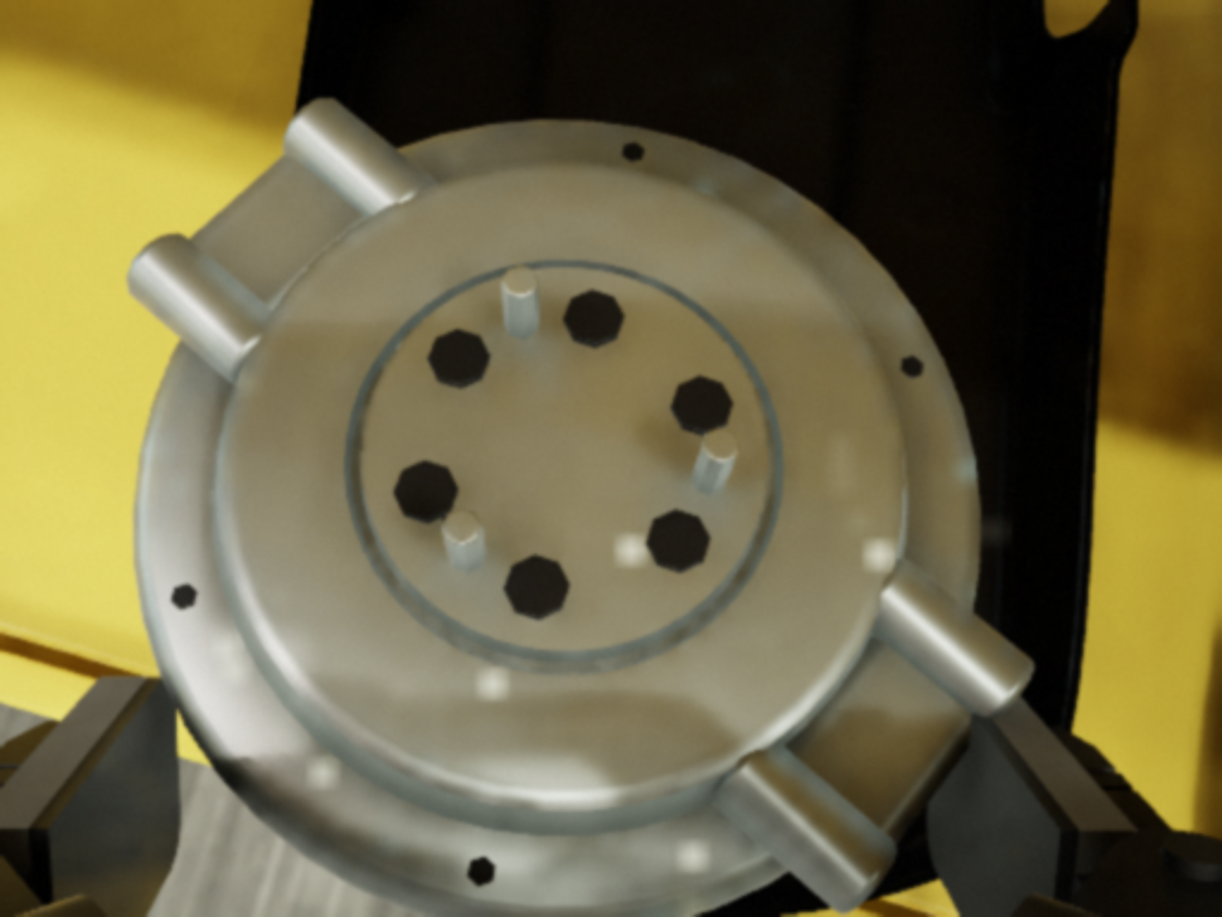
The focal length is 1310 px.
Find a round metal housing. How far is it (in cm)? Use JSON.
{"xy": [698, 481], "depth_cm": 13.3}
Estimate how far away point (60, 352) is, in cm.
26.1
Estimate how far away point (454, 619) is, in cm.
12.9
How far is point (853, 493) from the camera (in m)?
0.14
